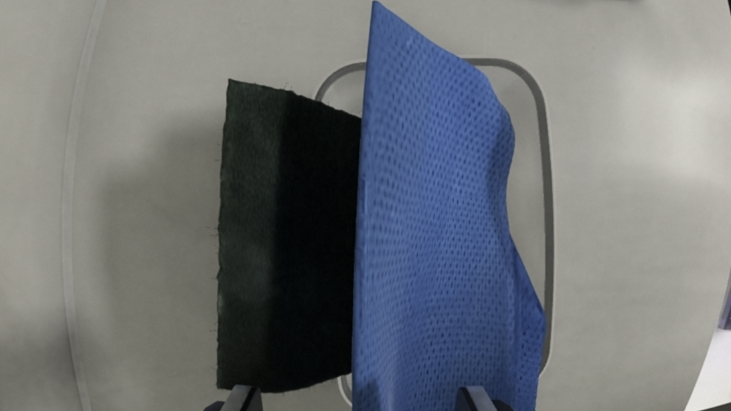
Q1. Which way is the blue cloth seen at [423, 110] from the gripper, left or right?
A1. right

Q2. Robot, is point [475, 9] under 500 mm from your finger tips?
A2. yes

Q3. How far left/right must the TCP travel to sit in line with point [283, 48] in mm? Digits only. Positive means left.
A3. 44

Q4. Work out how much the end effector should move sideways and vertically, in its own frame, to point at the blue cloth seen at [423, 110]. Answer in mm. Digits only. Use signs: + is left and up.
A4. [-25, 92]

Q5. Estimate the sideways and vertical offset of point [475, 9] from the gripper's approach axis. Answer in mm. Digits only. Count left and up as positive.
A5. [-74, 176]

